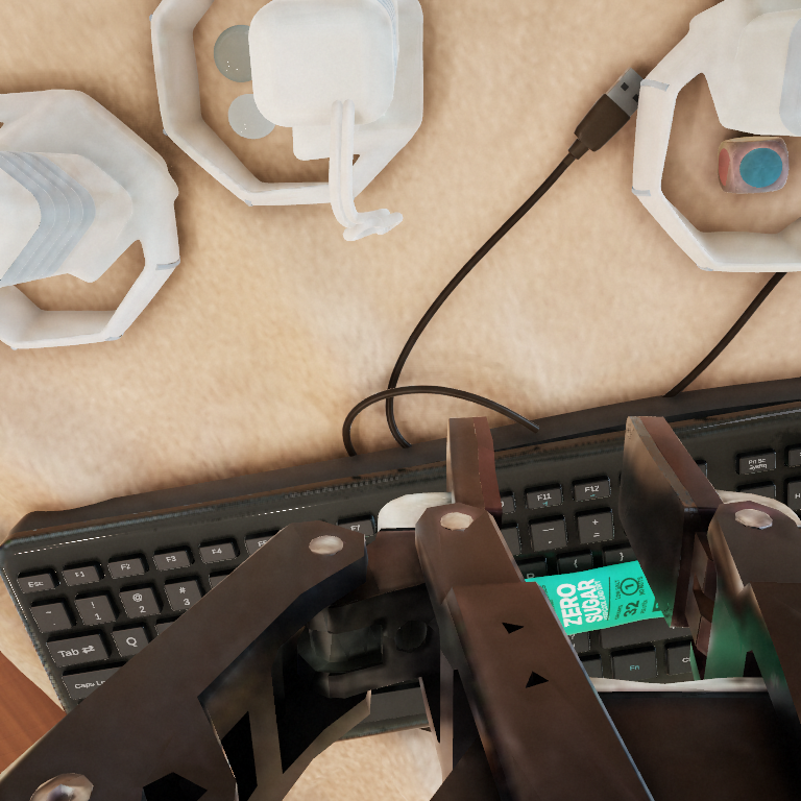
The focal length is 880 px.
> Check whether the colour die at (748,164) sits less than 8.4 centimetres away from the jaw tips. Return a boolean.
False
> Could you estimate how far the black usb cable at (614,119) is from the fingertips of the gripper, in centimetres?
19.4 centimetres
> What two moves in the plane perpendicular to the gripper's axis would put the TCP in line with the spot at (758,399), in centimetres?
Right: 11.3 centimetres, down: 5.6 centimetres
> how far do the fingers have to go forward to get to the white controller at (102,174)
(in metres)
0.143 metres
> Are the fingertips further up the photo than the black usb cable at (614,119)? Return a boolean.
False
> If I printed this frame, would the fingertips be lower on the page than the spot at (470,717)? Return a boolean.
False
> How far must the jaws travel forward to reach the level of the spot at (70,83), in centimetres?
19.2 centimetres
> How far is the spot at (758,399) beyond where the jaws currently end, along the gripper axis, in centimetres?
17.0 centimetres
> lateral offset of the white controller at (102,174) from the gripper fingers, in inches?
Left: 5.0 inches
